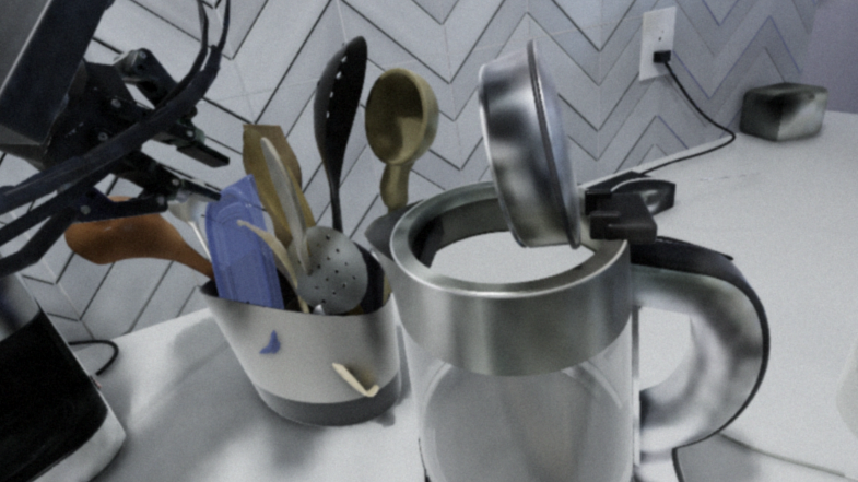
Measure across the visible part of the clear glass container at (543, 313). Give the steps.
True span ≈ 18.0 cm
Edge pixels: (417, 425), (652, 217)
Span in pixels = √((652 − 417)² + (425 − 217)²) = 314 px
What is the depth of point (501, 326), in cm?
17.5
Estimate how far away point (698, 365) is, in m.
0.228
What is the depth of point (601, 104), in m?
0.754
